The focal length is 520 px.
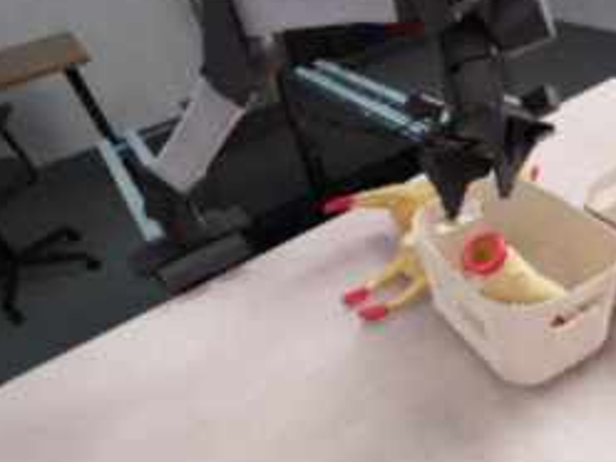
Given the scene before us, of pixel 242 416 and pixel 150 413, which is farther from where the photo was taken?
pixel 150 413

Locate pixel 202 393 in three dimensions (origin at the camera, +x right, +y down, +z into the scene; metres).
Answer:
(-0.138, 0.221, 0.721)

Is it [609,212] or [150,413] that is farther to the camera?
[150,413]

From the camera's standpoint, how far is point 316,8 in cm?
60.0

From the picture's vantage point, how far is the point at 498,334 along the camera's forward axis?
52.7cm

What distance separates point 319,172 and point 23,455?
671 mm

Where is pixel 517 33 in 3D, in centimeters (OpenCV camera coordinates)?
(21.1, -19.8, 52.0)

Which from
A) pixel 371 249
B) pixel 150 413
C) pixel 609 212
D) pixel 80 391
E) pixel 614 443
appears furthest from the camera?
pixel 371 249

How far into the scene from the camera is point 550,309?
0.478 metres

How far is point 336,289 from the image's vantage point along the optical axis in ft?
2.693

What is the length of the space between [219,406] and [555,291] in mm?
448

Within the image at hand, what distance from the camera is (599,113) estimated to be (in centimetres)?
105.8

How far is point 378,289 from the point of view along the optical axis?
791 millimetres

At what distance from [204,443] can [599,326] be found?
49.6 cm

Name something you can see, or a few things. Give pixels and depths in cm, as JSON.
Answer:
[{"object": "yellow rubber chicken", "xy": [527, 284], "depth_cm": 47.9}]

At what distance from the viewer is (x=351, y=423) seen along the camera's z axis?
1.979 ft

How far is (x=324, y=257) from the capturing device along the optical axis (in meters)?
0.902

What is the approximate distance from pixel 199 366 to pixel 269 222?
43.8 cm
